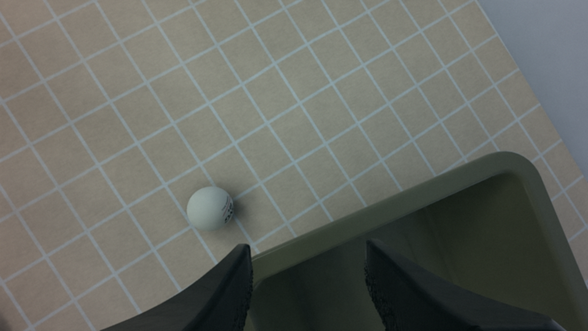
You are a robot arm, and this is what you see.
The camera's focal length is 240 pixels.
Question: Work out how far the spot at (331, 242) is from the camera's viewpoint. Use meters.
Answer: 0.161

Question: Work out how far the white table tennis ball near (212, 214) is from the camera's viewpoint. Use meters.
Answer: 0.204

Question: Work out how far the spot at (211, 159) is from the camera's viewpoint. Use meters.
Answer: 0.245

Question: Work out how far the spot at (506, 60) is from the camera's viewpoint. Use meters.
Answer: 0.289

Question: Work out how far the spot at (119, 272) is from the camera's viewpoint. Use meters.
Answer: 0.229

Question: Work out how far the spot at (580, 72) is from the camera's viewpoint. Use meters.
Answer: 0.245

